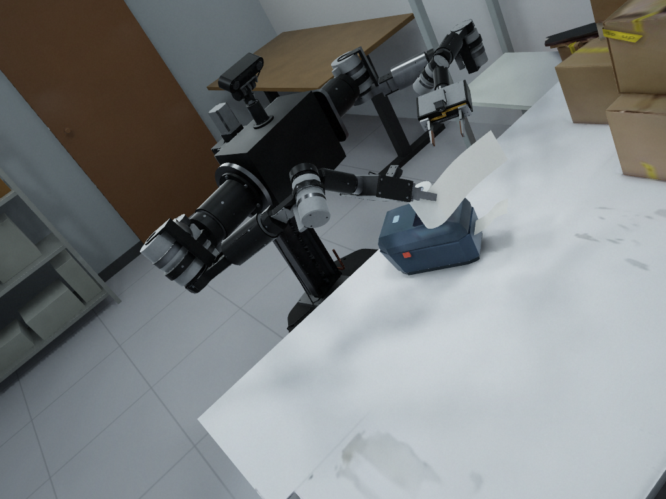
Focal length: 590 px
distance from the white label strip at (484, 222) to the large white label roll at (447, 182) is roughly 0.20 meters
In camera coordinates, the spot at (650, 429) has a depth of 0.94 meters.
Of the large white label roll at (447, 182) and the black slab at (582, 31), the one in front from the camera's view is the large white label roll.
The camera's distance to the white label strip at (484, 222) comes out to 1.43 meters.
